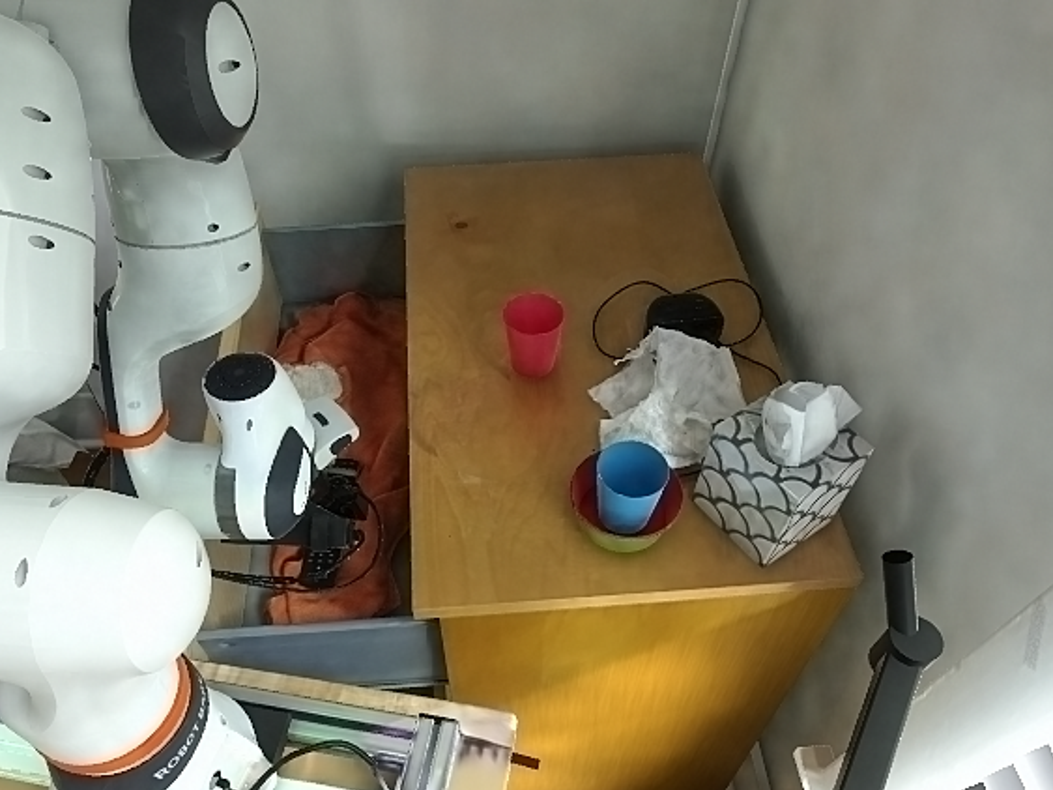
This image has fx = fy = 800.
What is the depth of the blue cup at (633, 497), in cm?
86.0
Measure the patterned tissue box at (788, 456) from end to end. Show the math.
Actual size ≈ 19.2 cm
Endpoints: (718, 527), (849, 396)
Size in the image = √((849 - 718)² + (527 - 396)²) = 185 px
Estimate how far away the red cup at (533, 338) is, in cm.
98.6
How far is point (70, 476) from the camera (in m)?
1.89
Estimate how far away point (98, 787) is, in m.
0.59
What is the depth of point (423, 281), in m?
1.14
